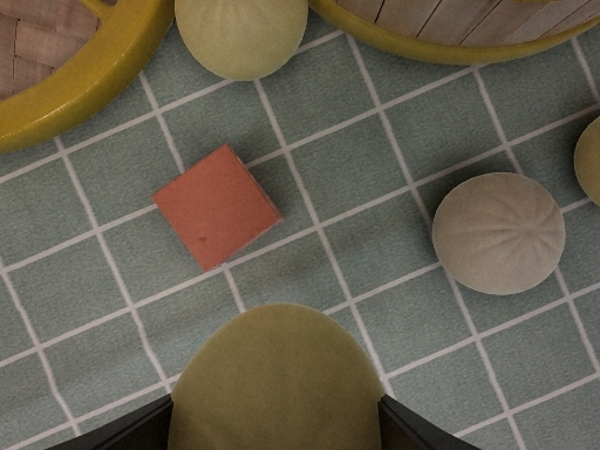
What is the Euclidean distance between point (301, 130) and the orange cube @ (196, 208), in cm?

6.4 cm

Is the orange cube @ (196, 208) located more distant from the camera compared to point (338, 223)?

no

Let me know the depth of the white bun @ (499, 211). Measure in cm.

14.1 cm

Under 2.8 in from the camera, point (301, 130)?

no

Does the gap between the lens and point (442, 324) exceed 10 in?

no

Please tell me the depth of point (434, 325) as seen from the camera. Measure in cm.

17.8 cm

